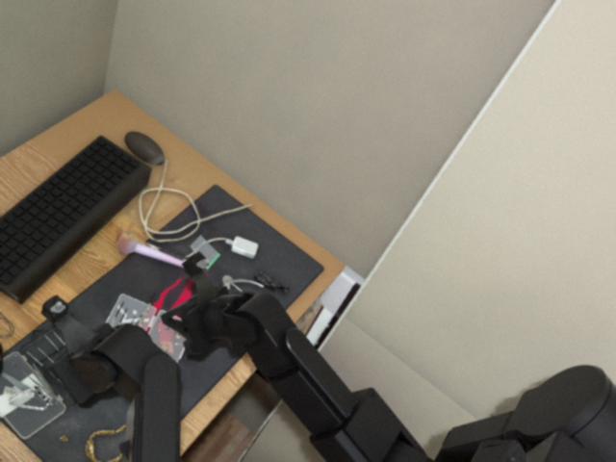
Depth of the black mouse @ [133, 141] minus depth of the spot at pixel [25, 1]?
1: 280 centimeters
2: 59 centimeters
3: 27 centimeters
4: 128 centimeters
Answer:
3
What's the depth to the lavender makeup brush @ [135, 244]?
1: 134 centimeters
2: 71 centimeters
Answer:
1
Which is closer to the camera if you compare the white cord @ [176, 240] and the spot at pixel [557, 294]?
1: the white cord @ [176, 240]
2: the spot at pixel [557, 294]
Answer:
2
Say how far the lavender makeup brush @ [135, 244] is from the black keyboard @ [76, 207].
1: 23 centimeters
2: 13 centimeters
Answer:
2
If you measured from the camera, would the black keyboard @ [76, 207] or the spot at pixel [395, 300] be closer?
1: the black keyboard @ [76, 207]
2: the spot at pixel [395, 300]
Answer:
2
What's the as-the-crow-flies distance from the white cord @ [176, 240] to the black mouse @ [133, 141]?
1: 49 centimeters
2: 23 centimeters
Answer:
2
Along the optical axis, what's the offset from the spot at pixel [73, 449] to the spot at pixel [226, 457]?
1: 89 centimeters
2: 144 centimeters
3: 55 centimeters
4: 34 centimeters
Answer:
1
What's the distance to the spot at pixel [323, 2] from the camera position?
1: 252 centimeters
2: 57 centimeters
3: 532 centimeters
4: 119 centimeters
Answer:
4
